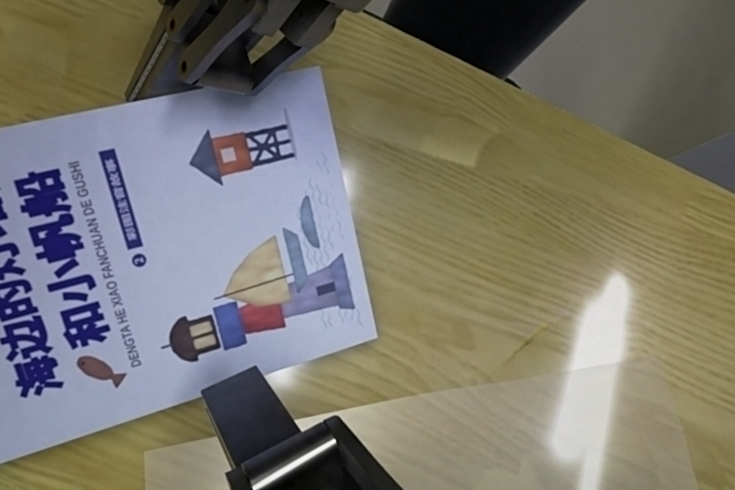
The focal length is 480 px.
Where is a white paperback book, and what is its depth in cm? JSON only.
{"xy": [21, 356], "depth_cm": 21.7}
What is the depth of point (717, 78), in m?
1.35
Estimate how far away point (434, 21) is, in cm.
43.6
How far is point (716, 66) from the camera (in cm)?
136.3
